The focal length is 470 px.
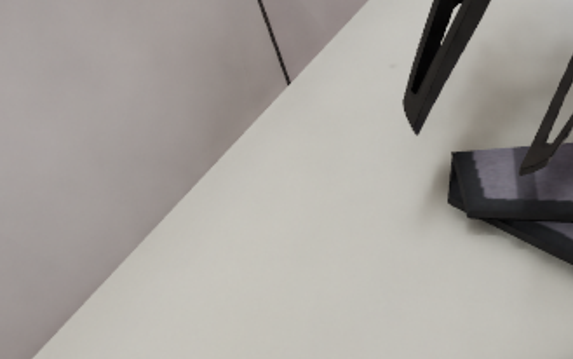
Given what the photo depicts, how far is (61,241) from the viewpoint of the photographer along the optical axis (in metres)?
0.200

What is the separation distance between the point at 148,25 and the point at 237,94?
6.0cm

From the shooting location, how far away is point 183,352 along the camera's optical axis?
0.541 ft

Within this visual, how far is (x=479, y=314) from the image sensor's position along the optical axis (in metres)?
0.135

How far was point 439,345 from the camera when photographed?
0.131 m

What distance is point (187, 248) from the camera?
0.689 ft

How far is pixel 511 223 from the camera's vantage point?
152mm

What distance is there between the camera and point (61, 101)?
199mm

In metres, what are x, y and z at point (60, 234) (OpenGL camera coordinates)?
(-0.084, -0.023, -0.199)

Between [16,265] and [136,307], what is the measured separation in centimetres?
4.2

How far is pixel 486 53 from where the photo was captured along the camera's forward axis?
0.263 metres

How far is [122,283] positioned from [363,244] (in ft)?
0.331

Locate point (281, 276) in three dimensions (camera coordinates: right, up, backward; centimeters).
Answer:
(-0.1, -3.7, -17.8)

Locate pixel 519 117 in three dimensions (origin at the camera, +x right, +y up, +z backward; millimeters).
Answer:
(109, 29, -206)

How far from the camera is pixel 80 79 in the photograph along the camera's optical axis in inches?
8.03

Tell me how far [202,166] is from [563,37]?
0.690 ft
